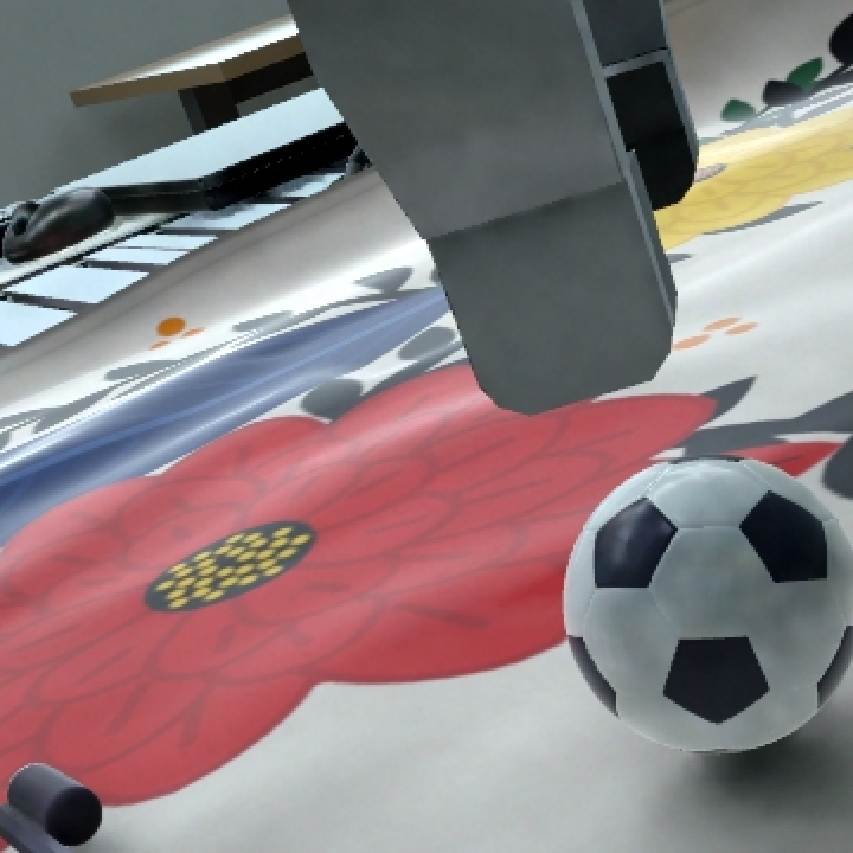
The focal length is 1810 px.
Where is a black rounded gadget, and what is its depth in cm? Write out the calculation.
Pixel: (62, 228)
Endpoints: (4, 238), (113, 206)
Size in the image = √((113 - 4)² + (238 - 206)²) = 114 px
Physical size ≈ 5.5 cm
Depth = focal length · physical size / size in the image = 1810 · 5.5 / 114 = 87.3 cm
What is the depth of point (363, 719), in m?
0.256
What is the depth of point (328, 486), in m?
0.369
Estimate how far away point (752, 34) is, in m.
0.661
